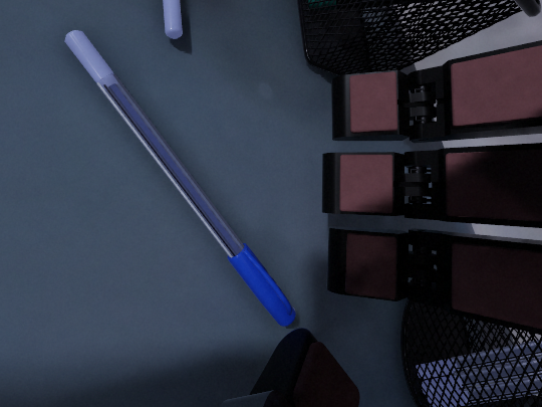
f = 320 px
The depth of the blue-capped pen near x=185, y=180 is 12.1 cm.
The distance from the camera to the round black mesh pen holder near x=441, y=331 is 22.6 cm.
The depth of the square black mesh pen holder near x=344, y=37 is 21.6 cm.
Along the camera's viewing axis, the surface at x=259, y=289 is 13.5 cm out.
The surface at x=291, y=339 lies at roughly 11.2 cm from the camera.
